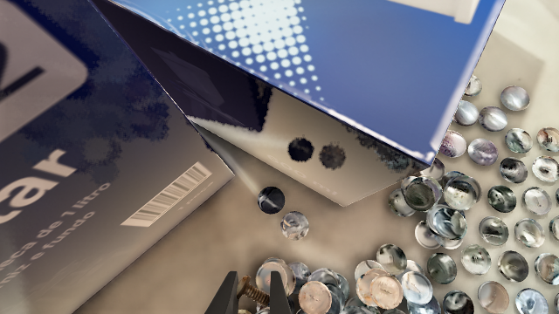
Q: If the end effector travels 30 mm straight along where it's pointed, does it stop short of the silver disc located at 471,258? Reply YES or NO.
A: YES
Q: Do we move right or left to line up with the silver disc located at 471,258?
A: right
